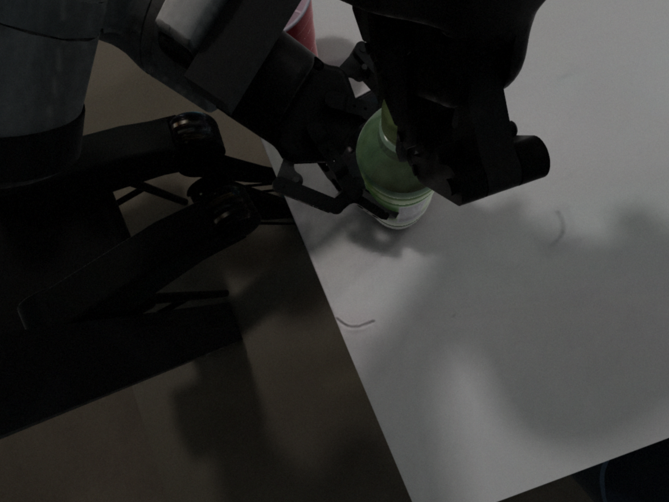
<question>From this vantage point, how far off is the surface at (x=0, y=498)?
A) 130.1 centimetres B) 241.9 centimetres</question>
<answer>A)</answer>
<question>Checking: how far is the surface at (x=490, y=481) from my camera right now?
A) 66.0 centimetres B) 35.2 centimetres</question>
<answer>B)</answer>
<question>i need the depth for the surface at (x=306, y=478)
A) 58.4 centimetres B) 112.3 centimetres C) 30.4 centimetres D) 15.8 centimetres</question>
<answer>B)</answer>
